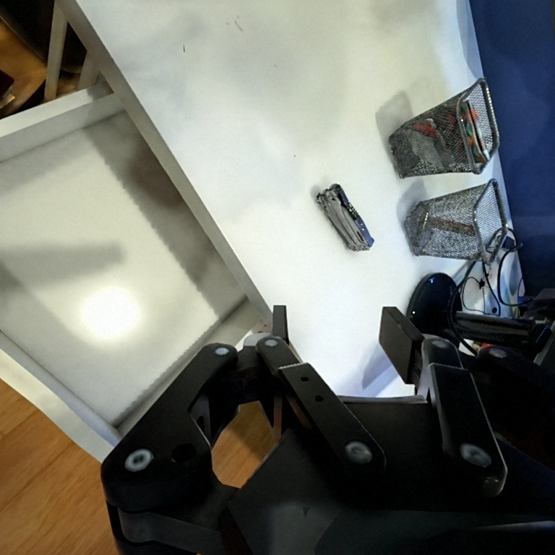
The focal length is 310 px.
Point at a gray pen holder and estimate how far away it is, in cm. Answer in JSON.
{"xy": [410, 227], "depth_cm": 50.8}
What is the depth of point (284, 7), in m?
0.339
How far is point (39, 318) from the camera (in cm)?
32.9
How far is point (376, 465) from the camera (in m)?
0.065
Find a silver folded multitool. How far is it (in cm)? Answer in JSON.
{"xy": [356, 228], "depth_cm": 37.4}
